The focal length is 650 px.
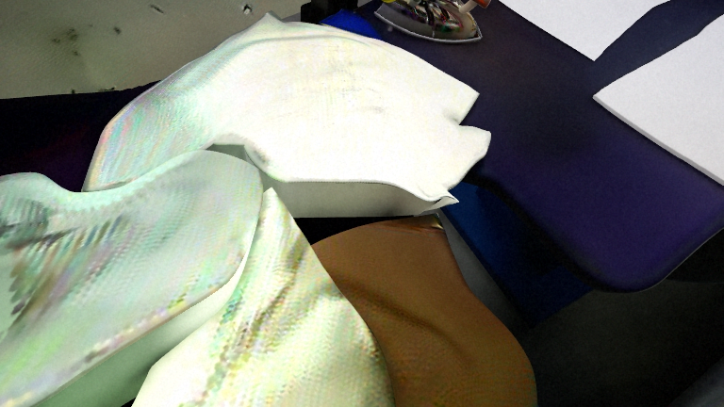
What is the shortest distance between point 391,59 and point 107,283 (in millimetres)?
638

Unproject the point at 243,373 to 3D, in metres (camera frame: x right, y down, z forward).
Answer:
(-0.143, 0.206, 0.788)

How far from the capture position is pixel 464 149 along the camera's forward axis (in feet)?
3.71

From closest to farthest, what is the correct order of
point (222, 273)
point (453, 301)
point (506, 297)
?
point (222, 273) < point (453, 301) < point (506, 297)

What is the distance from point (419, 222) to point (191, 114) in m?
0.41

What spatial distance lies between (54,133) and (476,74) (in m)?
0.78

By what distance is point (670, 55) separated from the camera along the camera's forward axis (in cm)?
131.6

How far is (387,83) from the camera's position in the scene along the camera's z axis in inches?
43.83

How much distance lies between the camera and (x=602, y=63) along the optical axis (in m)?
1.30

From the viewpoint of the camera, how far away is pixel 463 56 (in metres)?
1.27

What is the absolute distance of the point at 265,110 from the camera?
3.359 feet

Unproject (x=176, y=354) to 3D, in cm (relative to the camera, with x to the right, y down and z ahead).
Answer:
(-23.9, 19.5, 83.9)

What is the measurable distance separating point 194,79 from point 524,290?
3.667 ft

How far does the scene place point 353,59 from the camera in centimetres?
110.6

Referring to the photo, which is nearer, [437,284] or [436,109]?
[437,284]

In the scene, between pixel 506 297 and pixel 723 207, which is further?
pixel 506 297

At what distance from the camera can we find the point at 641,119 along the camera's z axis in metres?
1.22
